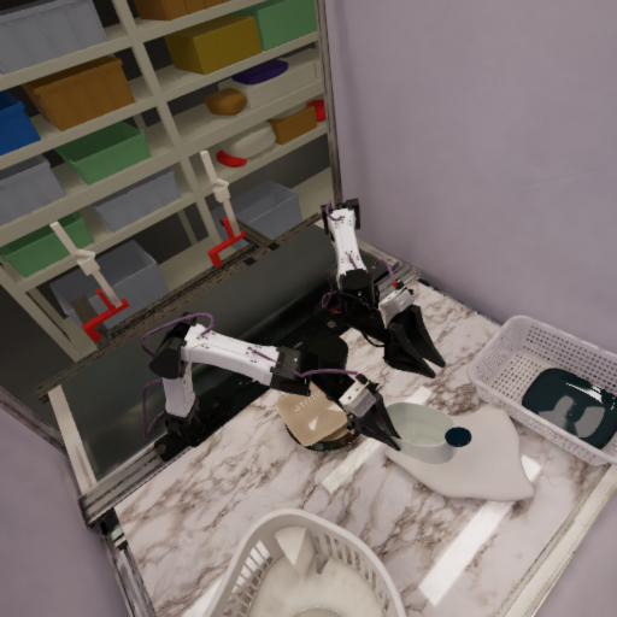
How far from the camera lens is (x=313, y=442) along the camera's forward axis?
96.1 centimetres

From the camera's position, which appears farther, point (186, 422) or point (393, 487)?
point (186, 422)

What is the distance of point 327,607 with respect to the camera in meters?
0.76

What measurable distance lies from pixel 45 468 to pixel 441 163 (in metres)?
1.29

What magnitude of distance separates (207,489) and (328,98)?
122.4cm

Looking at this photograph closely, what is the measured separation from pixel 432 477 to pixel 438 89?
0.92 meters

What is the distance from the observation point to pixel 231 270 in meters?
1.59

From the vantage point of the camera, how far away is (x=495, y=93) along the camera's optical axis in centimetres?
87.7

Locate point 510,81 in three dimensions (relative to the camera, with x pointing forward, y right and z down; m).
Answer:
(0.840, 0.424, -0.477)

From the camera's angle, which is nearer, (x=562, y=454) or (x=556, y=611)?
(x=556, y=611)

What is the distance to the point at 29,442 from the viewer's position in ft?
3.33

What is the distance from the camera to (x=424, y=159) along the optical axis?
44.40 inches

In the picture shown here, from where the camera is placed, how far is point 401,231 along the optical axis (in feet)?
4.47

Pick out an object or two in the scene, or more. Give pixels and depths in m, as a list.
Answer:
- white rectangular basket [519, 325]: 1.067 m
- white laundry basket [342, 587]: 0.790 m
- pale green dish [422, 425]: 0.782 m

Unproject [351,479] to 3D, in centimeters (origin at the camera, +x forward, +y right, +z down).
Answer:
(94.4, 10.1, 40.2)

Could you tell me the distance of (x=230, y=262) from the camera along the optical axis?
1.65 meters

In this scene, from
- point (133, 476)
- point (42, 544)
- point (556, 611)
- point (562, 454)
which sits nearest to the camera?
point (556, 611)

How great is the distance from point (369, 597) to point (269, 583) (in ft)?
0.66
